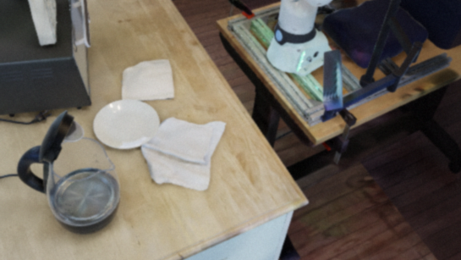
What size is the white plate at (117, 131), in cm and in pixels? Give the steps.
Real size ≈ 17.4 cm
Opposite edges: (93, 124), (159, 124)
Size in the image = 159 - 93 = 66 px
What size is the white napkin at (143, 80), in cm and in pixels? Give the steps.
Real size ≈ 14.6 cm
Opposite edges: (121, 81), (172, 79)
Size in the image = √((172 - 121)² + (81 - 79)²) = 51 px
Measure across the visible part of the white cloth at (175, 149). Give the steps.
Real size ≈ 18.1 cm
Opposite edges: (142, 144), (211, 156)
Size in the image = √((211 - 142)² + (156 - 144)²) = 70 px
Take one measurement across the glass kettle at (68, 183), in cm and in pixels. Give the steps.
Real size ≈ 16.2 cm
Opposite edges: (49, 203), (104, 148)
Size in the image = √((104 - 49)² + (203 - 148)²) = 78 px
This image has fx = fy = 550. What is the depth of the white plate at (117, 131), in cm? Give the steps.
Depth = focal length · real size / size in the image = 550 · 17.4 / 66 = 145.0 cm
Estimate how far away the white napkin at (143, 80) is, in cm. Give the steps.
Depth = focal length · real size / size in the image = 550 · 14.6 / 51 = 157.5 cm
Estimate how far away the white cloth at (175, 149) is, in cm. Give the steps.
Depth = focal length · real size / size in the image = 550 · 18.1 / 70 = 142.2 cm
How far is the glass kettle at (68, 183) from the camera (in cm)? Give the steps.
Depth = focal length · real size / size in the image = 550 · 16.2 / 78 = 114.2 cm
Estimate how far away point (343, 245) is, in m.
2.34
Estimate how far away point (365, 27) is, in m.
1.91
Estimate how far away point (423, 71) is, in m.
1.85
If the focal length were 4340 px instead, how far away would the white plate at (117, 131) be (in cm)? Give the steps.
Depth = focal length · real size / size in the image = 4340 · 17.4 / 66 = 1144.2 cm
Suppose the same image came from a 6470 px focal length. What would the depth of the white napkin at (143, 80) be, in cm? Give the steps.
Depth = focal length · real size / size in the image = 6470 · 14.6 / 51 = 1852.2 cm
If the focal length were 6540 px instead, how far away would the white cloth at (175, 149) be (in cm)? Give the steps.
Depth = focal length · real size / size in the image = 6540 · 18.1 / 70 = 1691.1 cm
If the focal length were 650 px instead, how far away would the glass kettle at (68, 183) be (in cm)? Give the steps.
Depth = focal length · real size / size in the image = 650 · 16.2 / 78 = 135.0 cm
